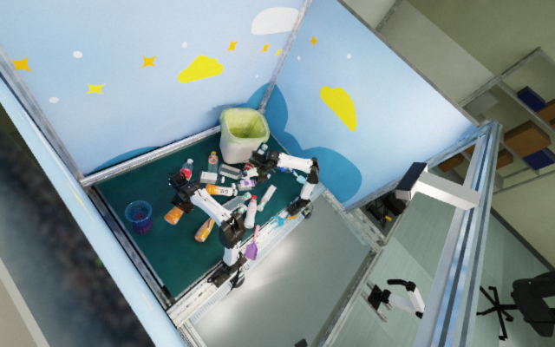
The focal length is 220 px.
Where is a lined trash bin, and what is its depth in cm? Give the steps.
Position in the image: (257, 132)
Endpoints: (219, 125), (267, 125)
Size in the image = 267 - 219 = 48 px
Actual size: about 29.2 cm
Distance from the camera = focal length * actual size / size in the image = 220 * 29.2 / 48 = 133.8 cm
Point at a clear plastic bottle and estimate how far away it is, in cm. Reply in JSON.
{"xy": [228, 206], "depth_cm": 125.9}
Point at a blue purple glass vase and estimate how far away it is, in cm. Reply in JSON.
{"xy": [141, 227], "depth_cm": 98.8}
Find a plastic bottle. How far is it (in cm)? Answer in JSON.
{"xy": [241, 183], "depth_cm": 136.3}
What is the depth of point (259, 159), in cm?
116.5
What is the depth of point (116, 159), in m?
1.111
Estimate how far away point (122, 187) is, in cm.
114.2
